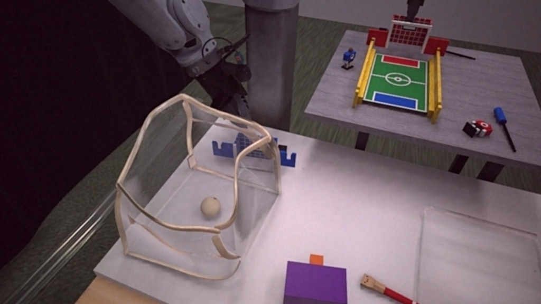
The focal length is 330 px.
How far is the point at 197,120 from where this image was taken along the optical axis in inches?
25.00

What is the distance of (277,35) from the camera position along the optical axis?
765 mm

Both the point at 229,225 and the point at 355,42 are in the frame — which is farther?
the point at 355,42

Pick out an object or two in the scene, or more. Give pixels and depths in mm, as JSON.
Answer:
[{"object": "clear container", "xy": [174, 128], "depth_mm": 651}, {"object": "red goal", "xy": [422, 30], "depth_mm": 832}, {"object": "side board", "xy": [366, 72], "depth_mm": 770}]

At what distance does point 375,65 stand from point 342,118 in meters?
0.232

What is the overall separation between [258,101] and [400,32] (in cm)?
40.4

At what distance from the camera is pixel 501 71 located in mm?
822

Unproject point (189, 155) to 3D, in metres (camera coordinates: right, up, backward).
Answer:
(-0.177, -0.009, -0.730)

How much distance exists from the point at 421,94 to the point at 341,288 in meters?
0.446

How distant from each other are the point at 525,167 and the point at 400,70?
0.333 m

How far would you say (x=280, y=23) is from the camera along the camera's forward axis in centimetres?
74.4

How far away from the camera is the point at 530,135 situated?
638 millimetres

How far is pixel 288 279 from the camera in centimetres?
52.6

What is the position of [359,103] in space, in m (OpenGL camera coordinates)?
(0.187, 0.102, -0.704)

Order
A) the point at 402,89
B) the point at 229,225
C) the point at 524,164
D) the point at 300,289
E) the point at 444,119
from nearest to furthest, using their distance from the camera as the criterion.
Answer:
the point at 229,225, the point at 300,289, the point at 524,164, the point at 444,119, the point at 402,89

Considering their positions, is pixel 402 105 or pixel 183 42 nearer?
pixel 183 42

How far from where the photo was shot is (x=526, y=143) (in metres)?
0.619

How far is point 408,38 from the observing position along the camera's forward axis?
85.5 centimetres
